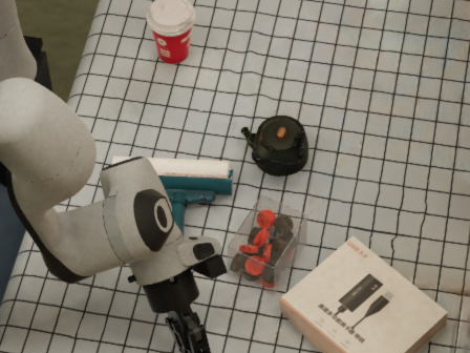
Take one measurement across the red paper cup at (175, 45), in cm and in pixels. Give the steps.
Real size ≈ 5.8 cm
Edge pixels: (156, 47), (189, 45)
Apparent size = √((189 − 156)² + (47 − 45)²) = 33 px
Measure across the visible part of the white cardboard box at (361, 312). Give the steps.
Real size ≈ 17.2 cm
Edge pixels: (322, 352), (400, 274)
Apparent size = √((400 − 322)² + (352 − 274)²) = 110 px
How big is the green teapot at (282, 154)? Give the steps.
Real size ≈ 10.0 cm
Edge pixels: (268, 118), (290, 175)
Apparent size = √((290 − 268)² + (175 − 118)²) = 61 px
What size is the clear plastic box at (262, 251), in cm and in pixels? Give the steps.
Real size ≈ 13.9 cm
Edge pixels: (243, 282), (290, 207)
Apparent size = √((290 − 243)² + (282 − 207)²) = 89 px
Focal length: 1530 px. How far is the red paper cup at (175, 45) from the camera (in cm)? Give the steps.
Depth = focal length × real size ÷ apparent size = 1530 × 5.8 ÷ 33 = 268.9 cm
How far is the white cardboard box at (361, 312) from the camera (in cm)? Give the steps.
Depth = focal length × real size ÷ apparent size = 1530 × 17.2 ÷ 110 = 239.2 cm
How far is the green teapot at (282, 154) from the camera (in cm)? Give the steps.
Depth = focal length × real size ÷ apparent size = 1530 × 10.0 ÷ 61 = 250.8 cm
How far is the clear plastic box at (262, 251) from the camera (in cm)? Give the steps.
Depth = focal length × real size ÷ apparent size = 1530 × 13.9 ÷ 89 = 239.0 cm
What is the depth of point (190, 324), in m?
2.189
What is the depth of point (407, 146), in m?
2.537
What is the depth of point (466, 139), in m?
2.538
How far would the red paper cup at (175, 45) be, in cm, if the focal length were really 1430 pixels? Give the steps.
Depth = focal length × real size ÷ apparent size = 1430 × 5.8 ÷ 33 = 251.3 cm
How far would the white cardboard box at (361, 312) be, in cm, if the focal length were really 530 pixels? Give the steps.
Depth = focal length × real size ÷ apparent size = 530 × 17.2 ÷ 110 = 82.9 cm
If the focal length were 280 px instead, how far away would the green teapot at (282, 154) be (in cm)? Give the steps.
Depth = focal length × real size ÷ apparent size = 280 × 10.0 ÷ 61 = 45.9 cm
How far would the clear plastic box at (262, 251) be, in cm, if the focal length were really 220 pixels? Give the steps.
Depth = focal length × real size ÷ apparent size = 220 × 13.9 ÷ 89 = 34.4 cm
